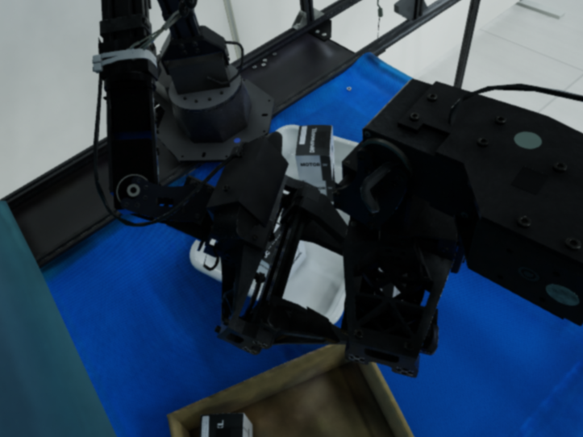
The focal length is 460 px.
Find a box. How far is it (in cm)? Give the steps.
Location: (318, 140)
Endpoints: (314, 124), (314, 180)
Apparent size = 180 - 124 = 56 px
Actual size ≈ 8.0 cm
Distance from the camera = focal length · actual size / apparent size = 460 · 8.0 / 56 = 65.7 cm
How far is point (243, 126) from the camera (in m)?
0.78
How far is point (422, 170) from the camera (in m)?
0.21
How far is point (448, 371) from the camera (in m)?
0.53
